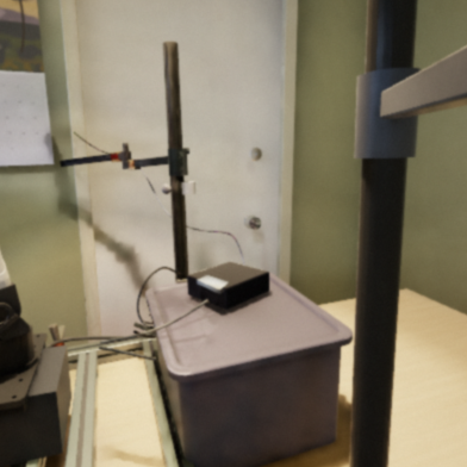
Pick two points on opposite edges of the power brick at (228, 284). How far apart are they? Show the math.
Actual size ≈ 16.1 cm
Edge pixels: (193, 296), (269, 272)
Apparent size = √((269 - 193)² + (296 - 272)²) = 80 px
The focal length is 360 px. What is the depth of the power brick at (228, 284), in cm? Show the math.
Distance = focal length × actual size / apparent size = 360 × 16.1 / 80 = 72.5 cm
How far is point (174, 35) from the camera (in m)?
1.357
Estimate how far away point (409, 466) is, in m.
0.558
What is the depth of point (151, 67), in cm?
134.3
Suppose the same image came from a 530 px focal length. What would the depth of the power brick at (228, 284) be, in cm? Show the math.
Distance = focal length × actual size / apparent size = 530 × 16.1 / 80 = 106.7 cm
